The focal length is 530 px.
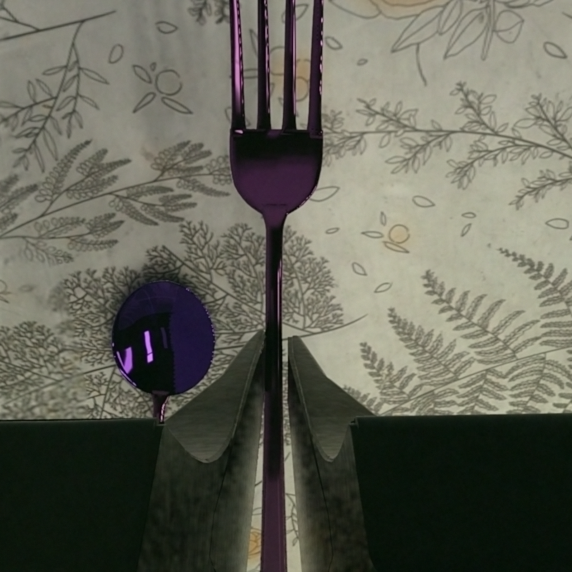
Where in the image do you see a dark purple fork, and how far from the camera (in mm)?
[291, 179], 135 mm

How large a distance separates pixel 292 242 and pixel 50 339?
10.1 centimetres

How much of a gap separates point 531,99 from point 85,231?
16.1cm

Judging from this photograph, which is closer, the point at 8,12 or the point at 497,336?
the point at 8,12

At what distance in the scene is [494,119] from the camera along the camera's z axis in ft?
0.590

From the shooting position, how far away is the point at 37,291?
0.644 feet

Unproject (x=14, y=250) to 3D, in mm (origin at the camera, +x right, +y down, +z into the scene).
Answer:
(-98, -13, 190)

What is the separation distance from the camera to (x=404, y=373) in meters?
0.217

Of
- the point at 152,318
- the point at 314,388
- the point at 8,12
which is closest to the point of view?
the point at 314,388

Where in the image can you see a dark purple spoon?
[165, 334]

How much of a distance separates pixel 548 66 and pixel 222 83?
108 millimetres

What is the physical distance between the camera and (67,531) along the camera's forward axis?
30 millimetres

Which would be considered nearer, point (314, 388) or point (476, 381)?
point (314, 388)

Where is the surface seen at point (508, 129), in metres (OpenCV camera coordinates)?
(0.076, -0.054, 0.181)

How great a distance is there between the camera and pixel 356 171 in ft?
0.606

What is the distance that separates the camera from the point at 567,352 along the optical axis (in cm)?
21.6

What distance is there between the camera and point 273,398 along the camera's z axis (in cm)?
14.9

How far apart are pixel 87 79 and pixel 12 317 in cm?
9.3

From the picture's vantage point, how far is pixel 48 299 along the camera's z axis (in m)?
0.198
